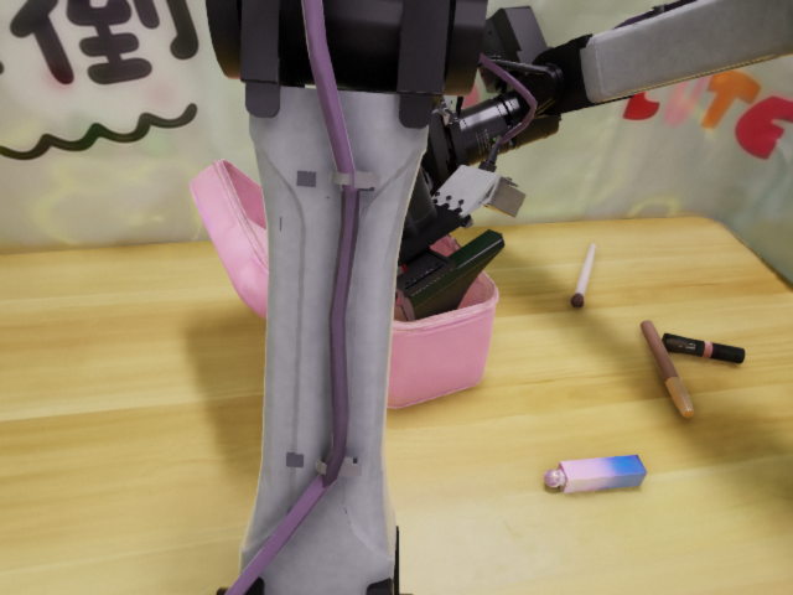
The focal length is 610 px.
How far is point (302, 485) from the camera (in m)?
0.232
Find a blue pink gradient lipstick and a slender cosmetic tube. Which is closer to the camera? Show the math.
Blue pink gradient lipstick: at (568, 481), depth ≈ 48.7 cm
Slender cosmetic tube: at (664, 358), depth ≈ 61.5 cm
Comparison: 48.7 < 61.5
Answer: blue pink gradient lipstick
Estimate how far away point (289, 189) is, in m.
0.212
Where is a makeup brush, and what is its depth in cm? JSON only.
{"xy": [579, 295], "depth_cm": 69.0}
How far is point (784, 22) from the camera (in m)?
0.391
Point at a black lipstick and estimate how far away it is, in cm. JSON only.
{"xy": [675, 343], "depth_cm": 63.2}
